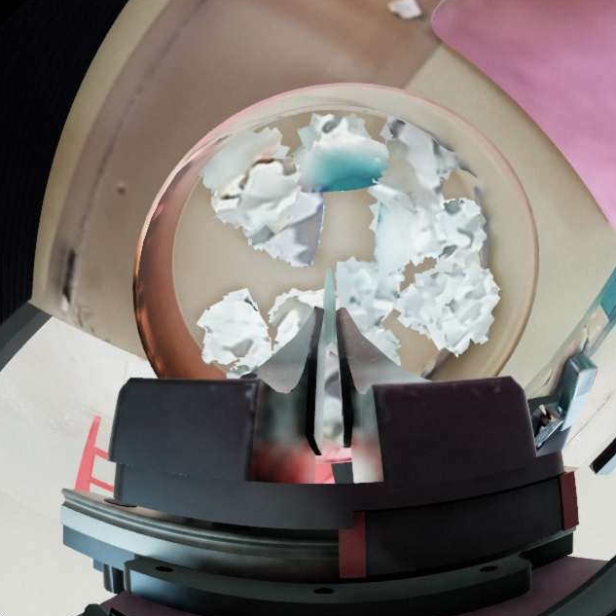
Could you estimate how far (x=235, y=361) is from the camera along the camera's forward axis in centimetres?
27.7

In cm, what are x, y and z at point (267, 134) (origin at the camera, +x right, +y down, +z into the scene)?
(-2.9, -11.6, 18.2)

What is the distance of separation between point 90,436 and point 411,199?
64.49 inches

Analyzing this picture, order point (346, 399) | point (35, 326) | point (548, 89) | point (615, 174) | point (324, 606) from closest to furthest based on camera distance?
1. point (324, 606)
2. point (346, 399)
3. point (548, 89)
4. point (615, 174)
5. point (35, 326)

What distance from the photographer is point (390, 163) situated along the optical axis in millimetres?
189

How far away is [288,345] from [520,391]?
7.7 centimetres

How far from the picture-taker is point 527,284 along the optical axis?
19.0 centimetres

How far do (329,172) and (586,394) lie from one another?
51.7 cm

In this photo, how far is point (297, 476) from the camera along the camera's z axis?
63mm

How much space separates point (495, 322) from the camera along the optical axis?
0.233m

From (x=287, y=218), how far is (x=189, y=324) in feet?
0.424

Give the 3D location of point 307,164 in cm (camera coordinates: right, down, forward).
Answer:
(-0.2, -9.4, 18.7)

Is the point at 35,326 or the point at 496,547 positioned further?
the point at 35,326

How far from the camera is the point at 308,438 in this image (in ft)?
0.276

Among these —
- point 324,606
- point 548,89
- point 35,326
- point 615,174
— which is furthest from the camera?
point 35,326

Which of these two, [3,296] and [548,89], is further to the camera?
[3,296]

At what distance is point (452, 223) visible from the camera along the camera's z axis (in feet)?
0.742

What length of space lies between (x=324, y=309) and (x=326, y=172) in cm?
10.3

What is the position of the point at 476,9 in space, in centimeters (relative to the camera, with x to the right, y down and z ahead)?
(9.6, -18.7, 10.3)

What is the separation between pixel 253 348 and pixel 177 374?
0.069 m

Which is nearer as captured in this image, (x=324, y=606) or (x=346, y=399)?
(x=324, y=606)

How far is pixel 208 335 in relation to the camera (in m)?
0.255

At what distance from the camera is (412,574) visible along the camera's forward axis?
0.083ft
